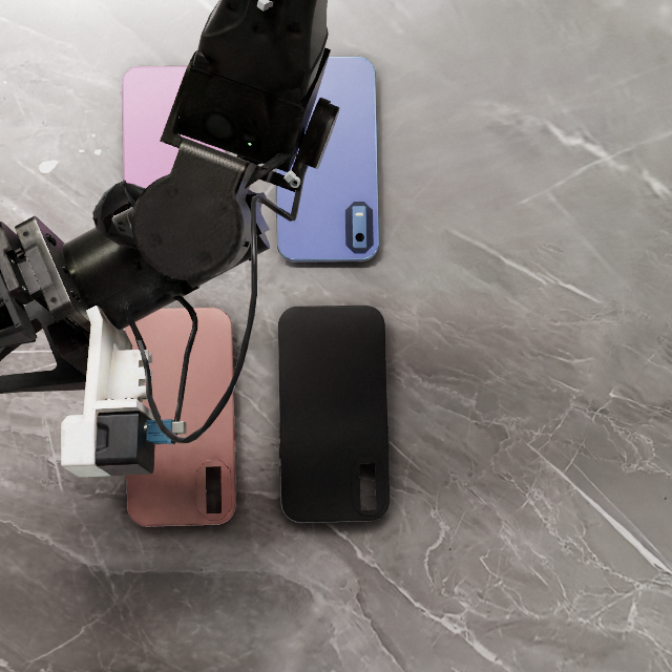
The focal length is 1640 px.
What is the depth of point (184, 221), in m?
0.855
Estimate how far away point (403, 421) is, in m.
1.150
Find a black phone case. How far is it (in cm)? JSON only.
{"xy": [335, 354], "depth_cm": 114.3}
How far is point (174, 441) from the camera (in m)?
0.871
